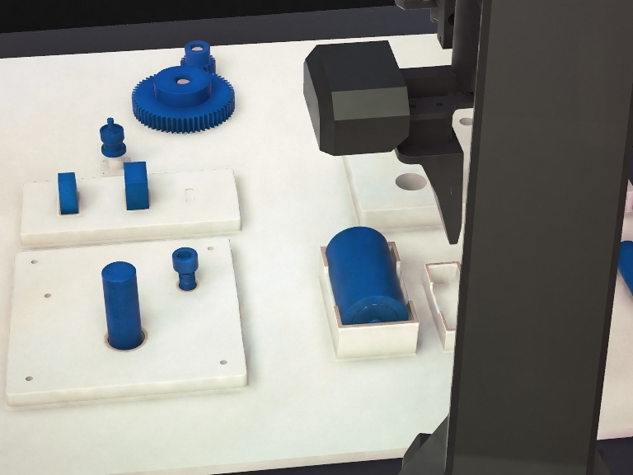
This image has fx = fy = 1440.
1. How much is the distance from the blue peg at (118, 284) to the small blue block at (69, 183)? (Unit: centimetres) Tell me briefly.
Estimated: 12 centimeters.
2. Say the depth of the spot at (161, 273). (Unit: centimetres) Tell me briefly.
73 centimeters from the camera.
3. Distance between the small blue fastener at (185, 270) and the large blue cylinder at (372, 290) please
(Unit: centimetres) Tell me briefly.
About 10 centimeters.
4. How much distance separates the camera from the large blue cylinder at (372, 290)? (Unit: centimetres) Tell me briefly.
Around 68 centimeters.
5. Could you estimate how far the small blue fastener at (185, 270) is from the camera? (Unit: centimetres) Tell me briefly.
Looks like 71 centimeters.
